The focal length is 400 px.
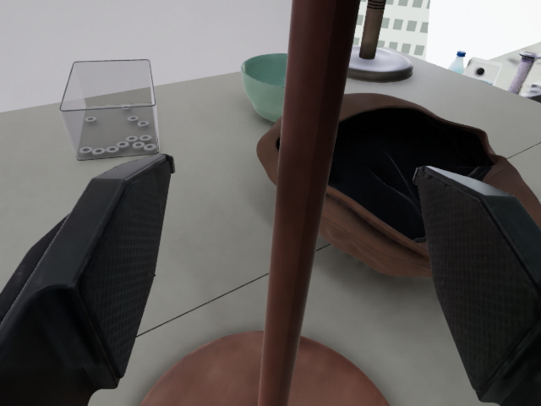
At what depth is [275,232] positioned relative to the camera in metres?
0.10

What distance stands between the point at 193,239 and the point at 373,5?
538 millimetres

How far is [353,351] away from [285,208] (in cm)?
19.7

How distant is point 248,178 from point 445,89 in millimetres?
429

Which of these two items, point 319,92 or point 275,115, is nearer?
point 319,92

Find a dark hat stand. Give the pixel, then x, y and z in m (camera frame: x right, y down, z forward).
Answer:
(366, 59), at (0.171, -0.255, 0.706)

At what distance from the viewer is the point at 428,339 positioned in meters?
0.27

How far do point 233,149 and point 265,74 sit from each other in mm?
159

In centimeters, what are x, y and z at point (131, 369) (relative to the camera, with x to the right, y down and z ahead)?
(-8.4, 10.0, 24.0)

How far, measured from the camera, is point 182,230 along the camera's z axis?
0.34 meters

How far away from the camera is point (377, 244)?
0.764 feet

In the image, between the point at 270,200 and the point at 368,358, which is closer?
the point at 368,358

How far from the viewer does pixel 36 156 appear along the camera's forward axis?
422 millimetres

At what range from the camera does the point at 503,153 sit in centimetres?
48.8

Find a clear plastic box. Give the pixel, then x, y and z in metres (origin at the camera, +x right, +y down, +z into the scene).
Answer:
(98, 121), at (-0.171, -0.081, 0.395)

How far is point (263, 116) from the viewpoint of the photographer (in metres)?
0.51

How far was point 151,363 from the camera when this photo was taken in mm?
244

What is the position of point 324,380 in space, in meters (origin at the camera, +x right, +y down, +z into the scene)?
(0.031, 0.102, 0.227)

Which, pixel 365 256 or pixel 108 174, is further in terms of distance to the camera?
pixel 365 256
